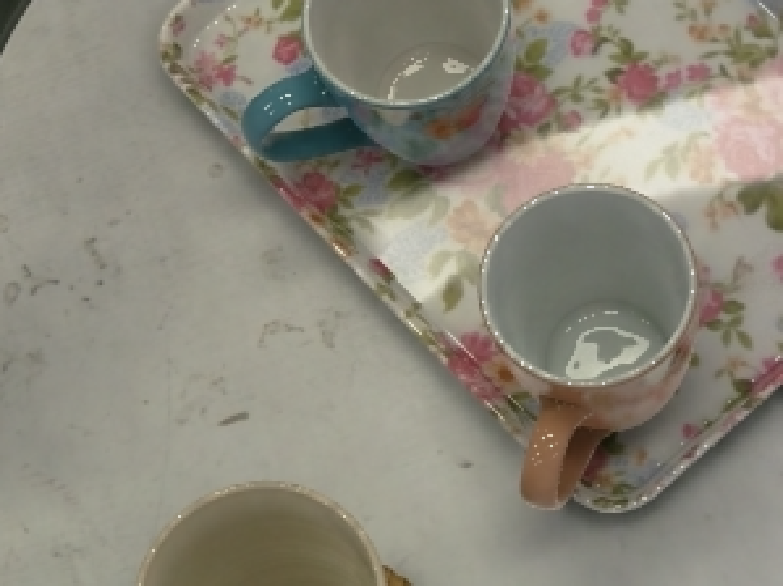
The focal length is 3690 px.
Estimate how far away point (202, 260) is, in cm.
154.0
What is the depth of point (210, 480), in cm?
150.2
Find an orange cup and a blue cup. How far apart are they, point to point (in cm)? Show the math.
Orange cup: at (616, 291), depth ~ 147.5 cm
Blue cup: at (401, 35), depth ~ 153.2 cm
Gap in the image plane ~ 13.2 cm
Depth gap = 153.2 - 147.5 = 5.7 cm
Distance = sqrt(gap in the image plane**2 + depth gap**2) = sqrt(13.2**2 + 5.7**2) = 14.4 cm
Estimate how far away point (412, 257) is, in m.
1.518
